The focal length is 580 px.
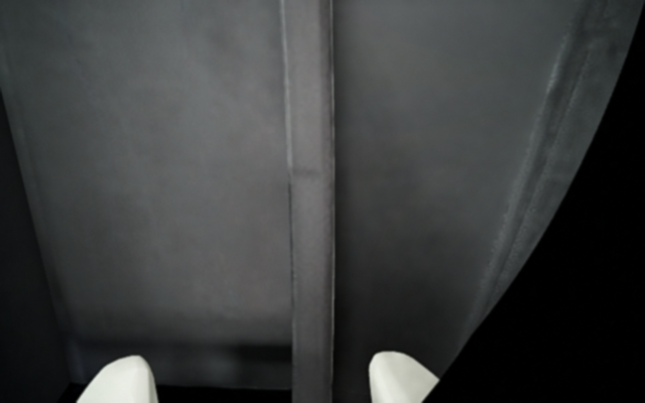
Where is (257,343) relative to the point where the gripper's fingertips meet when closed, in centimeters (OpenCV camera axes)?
(-1.4, 0.7, 5.1)

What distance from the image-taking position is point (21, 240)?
0.157 m

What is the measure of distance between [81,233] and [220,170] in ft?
0.148

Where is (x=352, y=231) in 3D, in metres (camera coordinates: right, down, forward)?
(0.008, 0.008, 0.162)

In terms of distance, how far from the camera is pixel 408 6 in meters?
0.137

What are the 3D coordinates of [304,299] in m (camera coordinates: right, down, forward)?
(-0.003, 0.019, 0.116)

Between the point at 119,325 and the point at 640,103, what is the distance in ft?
0.585

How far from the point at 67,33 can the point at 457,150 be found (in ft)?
0.330

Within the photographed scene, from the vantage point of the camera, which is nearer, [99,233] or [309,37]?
[309,37]

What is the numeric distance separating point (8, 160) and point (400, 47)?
0.104 m

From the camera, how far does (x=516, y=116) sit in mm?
146

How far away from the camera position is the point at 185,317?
0.173m

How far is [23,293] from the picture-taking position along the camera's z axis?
0.520 ft

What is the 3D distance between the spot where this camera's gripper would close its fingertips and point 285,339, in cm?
5.1

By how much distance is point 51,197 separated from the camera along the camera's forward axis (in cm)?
16.0

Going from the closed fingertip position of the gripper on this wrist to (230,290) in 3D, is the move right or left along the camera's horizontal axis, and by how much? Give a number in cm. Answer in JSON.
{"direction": "left", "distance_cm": 2.1}

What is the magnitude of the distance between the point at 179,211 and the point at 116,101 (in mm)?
33

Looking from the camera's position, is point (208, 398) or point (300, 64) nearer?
point (300, 64)

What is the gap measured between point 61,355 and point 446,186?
0.126 metres

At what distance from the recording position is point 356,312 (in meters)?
0.173

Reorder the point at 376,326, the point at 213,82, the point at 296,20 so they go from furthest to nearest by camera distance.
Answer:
the point at 376,326
the point at 213,82
the point at 296,20

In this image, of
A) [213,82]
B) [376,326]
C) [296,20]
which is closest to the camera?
[296,20]

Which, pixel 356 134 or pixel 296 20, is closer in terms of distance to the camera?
pixel 296 20

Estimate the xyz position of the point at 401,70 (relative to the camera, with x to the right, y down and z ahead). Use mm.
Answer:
(19, -32, 143)

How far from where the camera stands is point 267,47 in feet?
0.459

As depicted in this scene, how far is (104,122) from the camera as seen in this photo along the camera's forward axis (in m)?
0.150

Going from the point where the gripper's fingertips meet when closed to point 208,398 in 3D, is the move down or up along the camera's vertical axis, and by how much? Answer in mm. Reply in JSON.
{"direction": "down", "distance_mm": 25}
